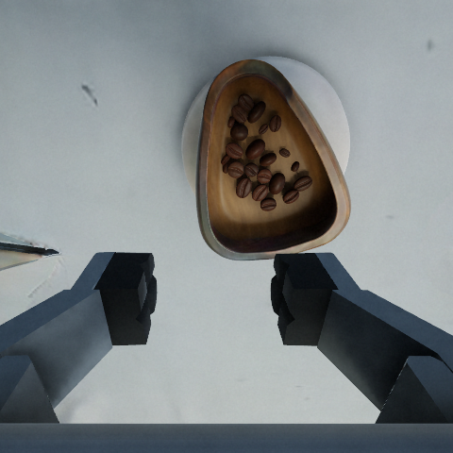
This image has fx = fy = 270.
> How far forward must the end effector still travel before its fingertips draw even with pixel column 232, row 339, in centimeters?
14.7
> Report the distance pixel column 72, row 12 lies ahead of the fingertips along the gripper's heading. Give it in centimeters.
15.2
> What is the two-direction offset between the gripper axis and pixel column 72, row 12, in centimeters? Positive means right and up.
(-8.9, 9.0)
> what in-plane offset gets the end effector aligned with pixel column 232, row 339 in the wrist cam view
Give it in centimeters. Count right and up as positive.
(2.5, -20.4)
